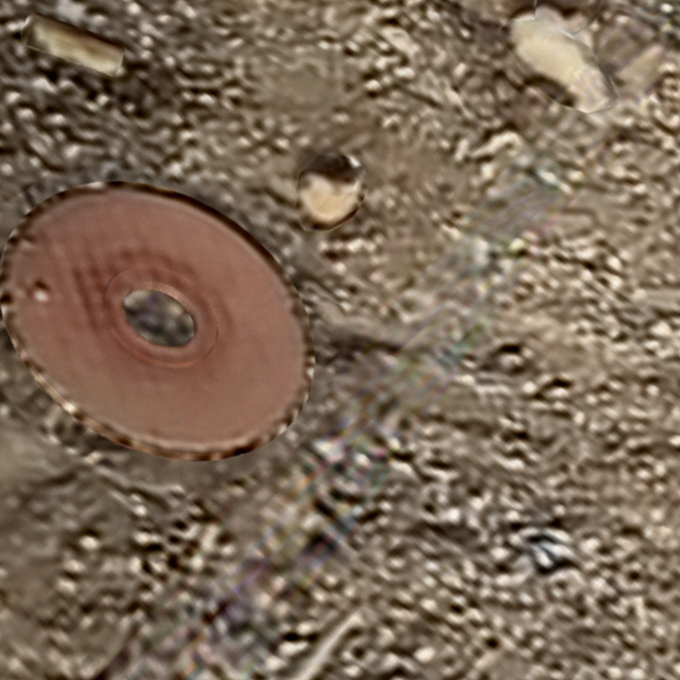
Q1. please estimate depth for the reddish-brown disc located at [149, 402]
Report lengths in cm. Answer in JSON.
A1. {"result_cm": 62.3}

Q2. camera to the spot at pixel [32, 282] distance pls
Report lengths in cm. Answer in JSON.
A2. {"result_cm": 62.8}

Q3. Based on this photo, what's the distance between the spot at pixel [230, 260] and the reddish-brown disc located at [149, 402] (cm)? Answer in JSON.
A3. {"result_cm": 4.5}

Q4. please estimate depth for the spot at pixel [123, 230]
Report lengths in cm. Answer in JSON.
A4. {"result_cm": 64.7}

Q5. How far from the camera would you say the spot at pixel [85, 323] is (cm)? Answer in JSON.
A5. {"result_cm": 62.9}

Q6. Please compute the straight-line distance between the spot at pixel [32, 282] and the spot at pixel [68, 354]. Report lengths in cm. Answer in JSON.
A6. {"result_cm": 1.8}

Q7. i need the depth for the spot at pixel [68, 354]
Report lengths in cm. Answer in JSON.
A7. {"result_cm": 62.1}

